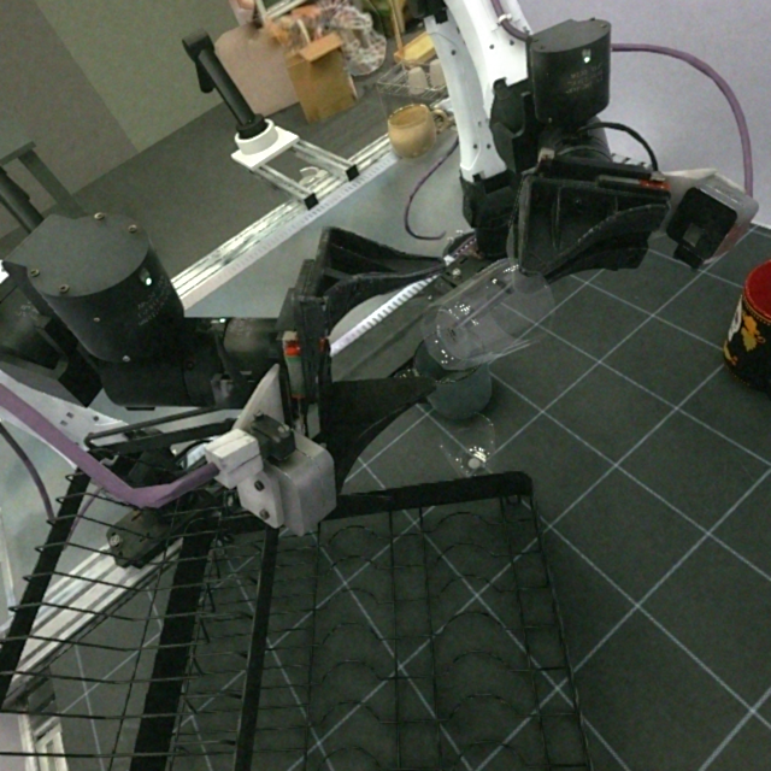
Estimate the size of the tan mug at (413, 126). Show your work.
Real size: about 11.0 cm
Endpoints: (396, 152), (427, 108)
Size in pixels = sqrt((427 - 396)^2 + (152 - 108)^2) = 54 px
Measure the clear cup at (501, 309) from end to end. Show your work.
Real size: about 8.9 cm
Endpoints: (426, 347), (549, 285)
Size in pixels = sqrt((549 - 426)^2 + (347 - 285)^2) = 138 px
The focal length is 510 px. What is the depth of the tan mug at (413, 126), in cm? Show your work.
Depth = focal length * real size / size in pixels = 510 * 11.0 / 54 = 103.9 cm
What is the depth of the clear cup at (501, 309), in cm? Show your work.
Depth = focal length * real size / size in pixels = 510 * 8.9 / 138 = 32.9 cm
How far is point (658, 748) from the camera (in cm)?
42.4
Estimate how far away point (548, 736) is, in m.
0.449
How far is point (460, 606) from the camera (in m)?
0.534
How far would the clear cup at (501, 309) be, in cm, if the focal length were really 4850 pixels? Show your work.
Depth = focal length * real size / size in pixels = 4850 * 8.9 / 138 = 312.8 cm
